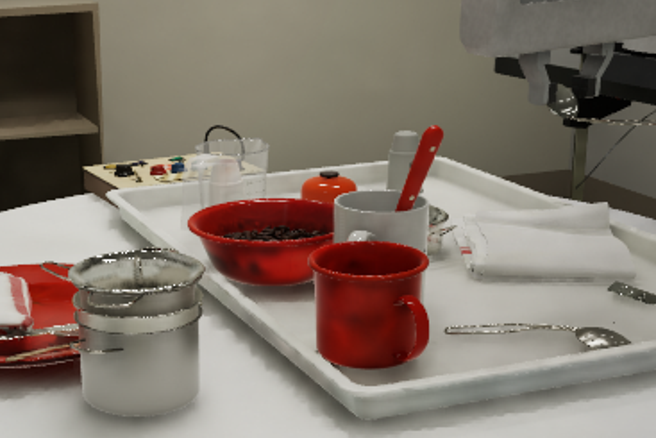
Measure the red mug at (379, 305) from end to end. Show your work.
Physical size ≈ 8.7 cm
Opposite edges: (314, 305), (423, 305)
Size in pixels = 423 - 314 = 109 px
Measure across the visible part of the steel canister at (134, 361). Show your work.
Physical size ≈ 8.8 cm
Opposite edges: (80, 366), (200, 357)
Size in pixels = √((200 - 80)² + (366 - 357)²) = 120 px
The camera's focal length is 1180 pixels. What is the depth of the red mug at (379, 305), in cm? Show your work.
Distance = focal length · physical size / size in pixels = 1180 · 8.7 / 109 = 94.2 cm
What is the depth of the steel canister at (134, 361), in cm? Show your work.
Distance = focal length · physical size / size in pixels = 1180 · 8.8 / 120 = 86.5 cm
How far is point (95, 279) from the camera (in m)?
0.857
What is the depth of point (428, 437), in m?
0.812
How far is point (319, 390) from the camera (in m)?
0.894
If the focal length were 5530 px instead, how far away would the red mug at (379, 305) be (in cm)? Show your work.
Distance = focal length · physical size / size in pixels = 5530 · 8.7 / 109 = 441.4 cm
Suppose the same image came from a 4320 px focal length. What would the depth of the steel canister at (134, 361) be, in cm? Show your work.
Distance = focal length · physical size / size in pixels = 4320 · 8.8 / 120 = 316.8 cm
